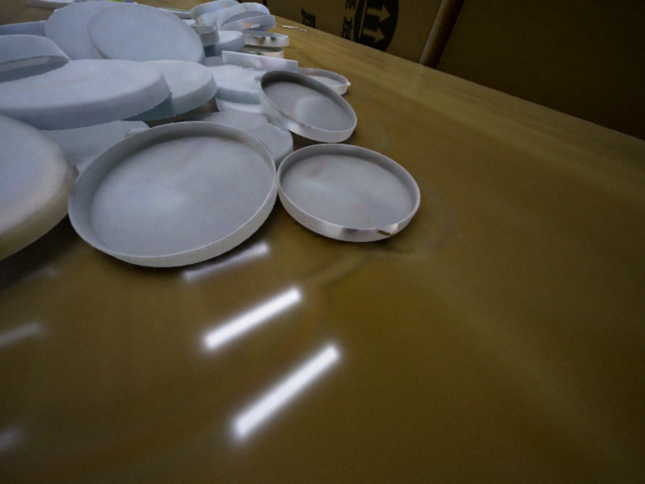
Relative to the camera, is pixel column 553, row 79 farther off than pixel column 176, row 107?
yes

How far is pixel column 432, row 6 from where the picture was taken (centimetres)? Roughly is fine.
29

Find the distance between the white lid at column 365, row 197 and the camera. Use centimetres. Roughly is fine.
8

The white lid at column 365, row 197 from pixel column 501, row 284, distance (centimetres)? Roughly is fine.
5

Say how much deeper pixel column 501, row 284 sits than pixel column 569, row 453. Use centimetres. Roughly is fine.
2

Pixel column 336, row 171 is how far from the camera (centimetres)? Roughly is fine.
9

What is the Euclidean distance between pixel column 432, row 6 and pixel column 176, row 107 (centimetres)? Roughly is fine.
42

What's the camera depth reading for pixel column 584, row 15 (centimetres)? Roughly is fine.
21

